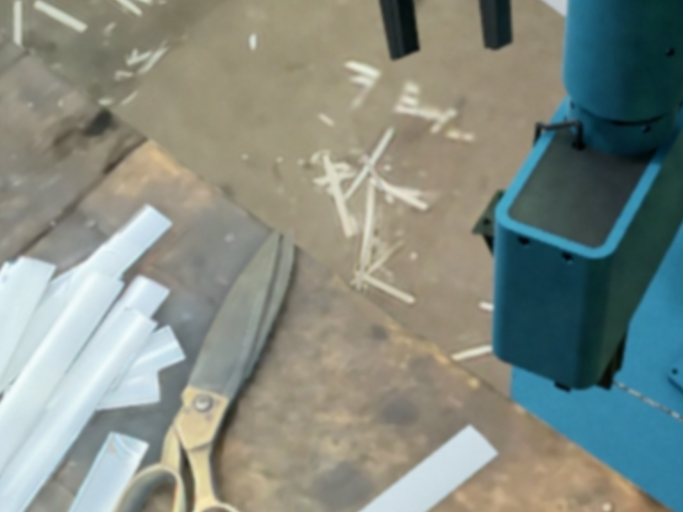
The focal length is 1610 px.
- estimated depth of the surface at <308, 314> (metres): 0.949
- the scissors @ <235, 366> depth (metres): 0.923
- the white strip @ <47, 364> distance from viewpoint (metres): 0.931
- straight-line distance the white strip @ <47, 364> to the surface at <13, 400> (metres): 0.028
- the surface at <13, 400> camera range (metres): 0.922
